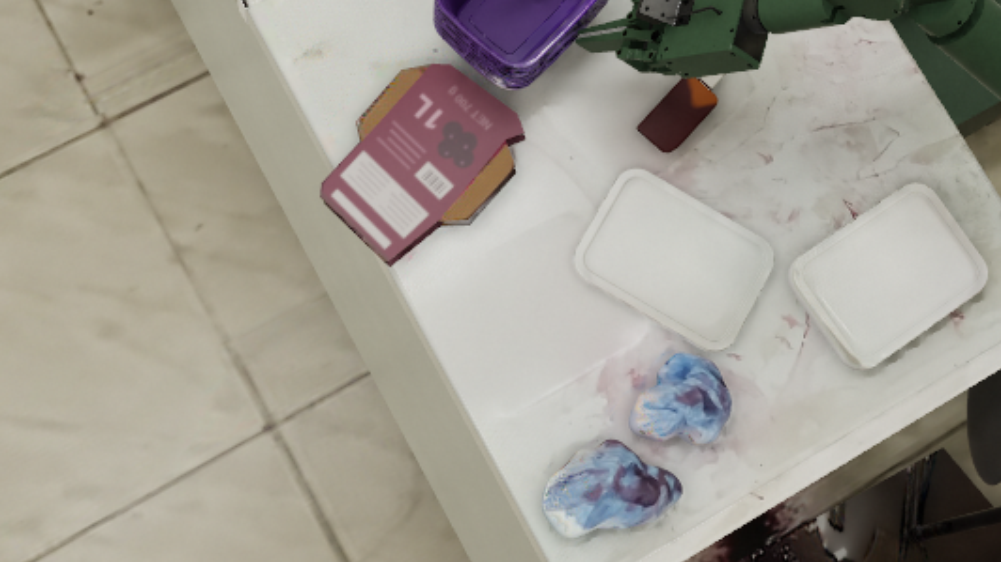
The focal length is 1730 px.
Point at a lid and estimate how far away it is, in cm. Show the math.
Position in the image: (896, 284)
Edges: (852, 221), (928, 328)
Size in pixels = √((928 − 852)² + (328 − 221)²) = 131 px
Real size ≈ 13.0 cm
Depth = focal length × real size ÷ size in pixels = 1730 × 13.0 ÷ 131 = 171.7 cm
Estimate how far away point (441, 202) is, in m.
1.70
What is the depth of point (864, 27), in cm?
184.7
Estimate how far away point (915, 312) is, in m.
1.74
